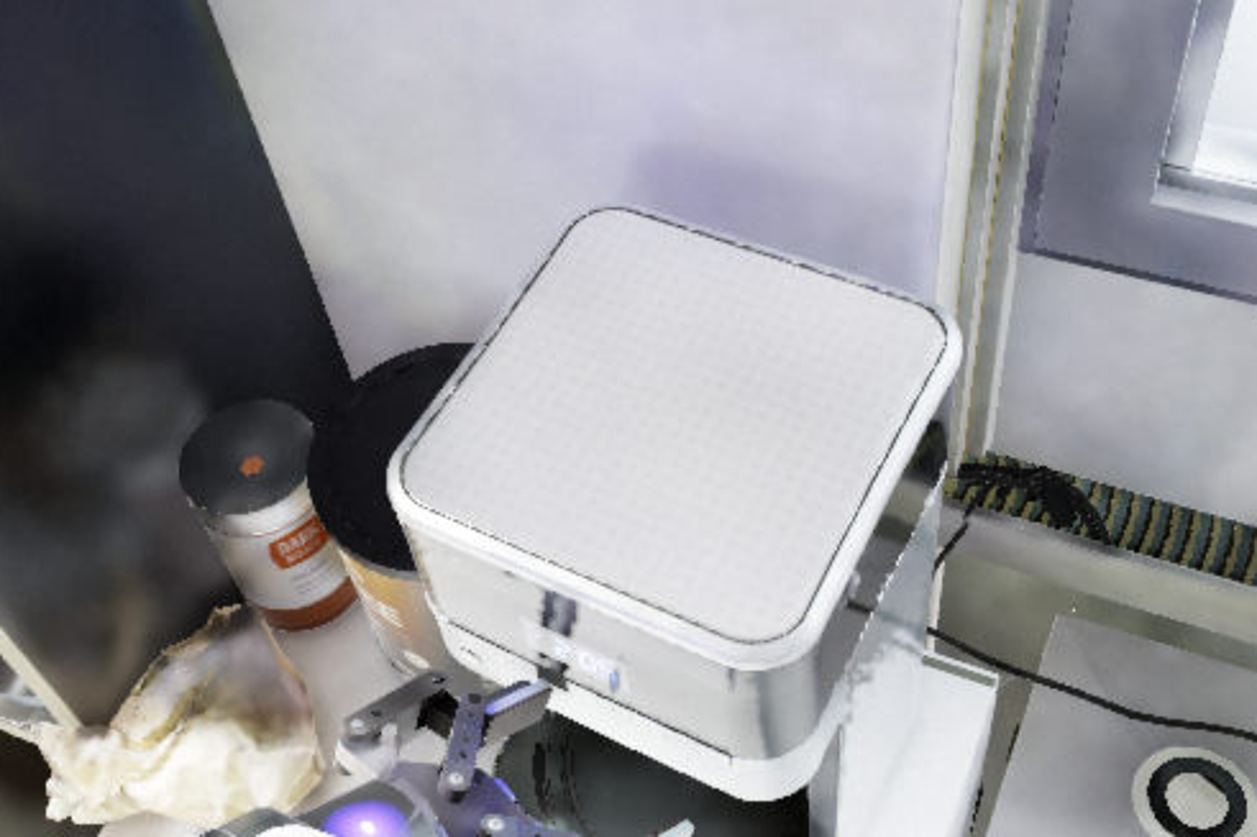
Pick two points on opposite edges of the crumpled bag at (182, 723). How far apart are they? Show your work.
True span ≈ 16.2 cm
Opposite edges: (42, 754), (309, 697)
Span in pixels = √((309 − 42)² + (754 − 697)²) = 273 px
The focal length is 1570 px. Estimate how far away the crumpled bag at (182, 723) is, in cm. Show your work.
Depth = focal length × true span ÷ span in pixels = 1570 × 16.2 ÷ 273 = 93.2 cm
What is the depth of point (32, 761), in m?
1.897
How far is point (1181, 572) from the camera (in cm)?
98.4
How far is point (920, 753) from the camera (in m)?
0.946
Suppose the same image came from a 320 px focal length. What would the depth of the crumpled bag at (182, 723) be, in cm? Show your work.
Depth = focal length × true span ÷ span in pixels = 320 × 16.2 ÷ 273 = 19.0 cm
